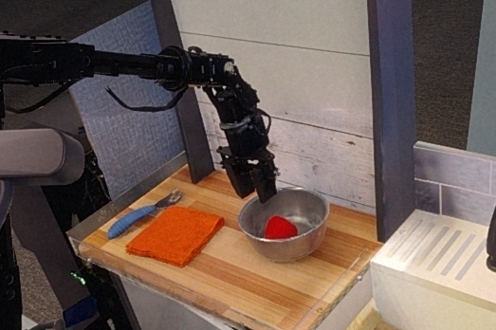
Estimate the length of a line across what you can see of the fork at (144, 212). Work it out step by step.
Actual span ≈ 12.6 cm
Edge pixels: (107, 233), (179, 193)
Span in the image = sqrt((179 - 107)^2 + (233 - 193)^2) = 82 px
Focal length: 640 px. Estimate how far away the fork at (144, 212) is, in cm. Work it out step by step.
Distance = focal length * actual span / span in the image = 640 * 12.6 / 82 = 98.3 cm
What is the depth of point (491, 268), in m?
0.73
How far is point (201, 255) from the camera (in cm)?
85.0
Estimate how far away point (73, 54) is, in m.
0.51
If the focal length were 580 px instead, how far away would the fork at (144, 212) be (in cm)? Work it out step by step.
Distance = focal length * actual span / span in the image = 580 * 12.6 / 82 = 89.1 cm
